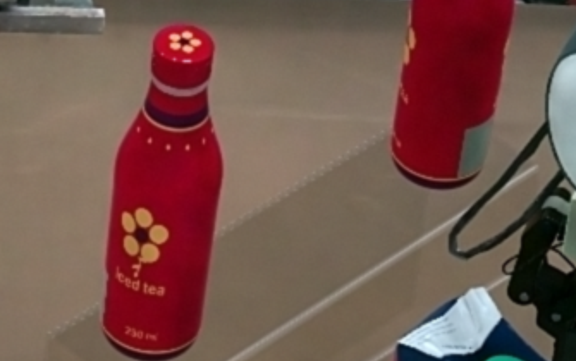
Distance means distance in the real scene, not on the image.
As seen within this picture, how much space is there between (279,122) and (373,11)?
0.121 meters

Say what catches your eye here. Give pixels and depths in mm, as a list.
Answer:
- red bottle (176, 207): 2213 mm

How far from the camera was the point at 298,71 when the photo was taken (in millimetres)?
2701

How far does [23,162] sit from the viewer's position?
261.7 centimetres

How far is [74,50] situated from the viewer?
2695 millimetres

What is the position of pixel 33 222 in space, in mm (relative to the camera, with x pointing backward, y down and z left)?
(-2580, 23, 140)

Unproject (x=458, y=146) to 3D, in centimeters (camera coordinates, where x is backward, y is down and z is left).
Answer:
(-238.1, -1.7, -8.6)

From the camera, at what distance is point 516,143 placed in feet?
8.763

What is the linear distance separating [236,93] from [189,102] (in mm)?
493

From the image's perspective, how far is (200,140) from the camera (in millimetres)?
2203

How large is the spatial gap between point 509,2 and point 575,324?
163 millimetres

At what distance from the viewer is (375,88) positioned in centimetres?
269.6

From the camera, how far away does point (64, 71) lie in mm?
2680

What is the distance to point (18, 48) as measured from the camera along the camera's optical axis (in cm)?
269.1
